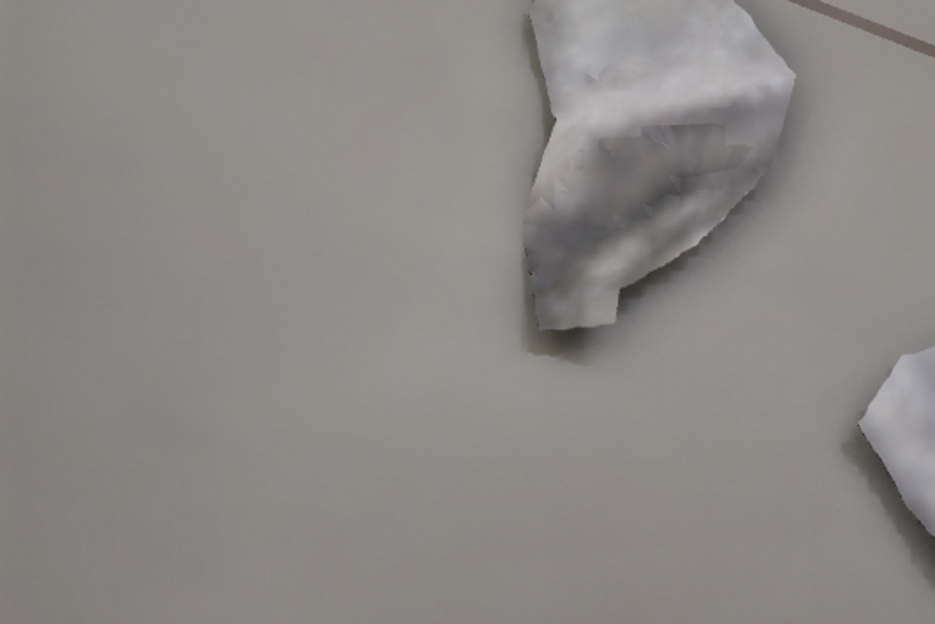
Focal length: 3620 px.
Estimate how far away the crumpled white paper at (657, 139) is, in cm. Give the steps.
Actual size ≈ 4.9 cm
Edges: (549, 137), (778, 143)
Size in pixels = √((778 − 549)² + (143 − 137)²) = 229 px
Depth = focal length × actual size / size in pixels = 3620 × 4.9 / 229 = 77.5 cm
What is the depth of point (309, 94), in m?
0.791
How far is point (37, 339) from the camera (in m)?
0.761
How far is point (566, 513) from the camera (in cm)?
74.4
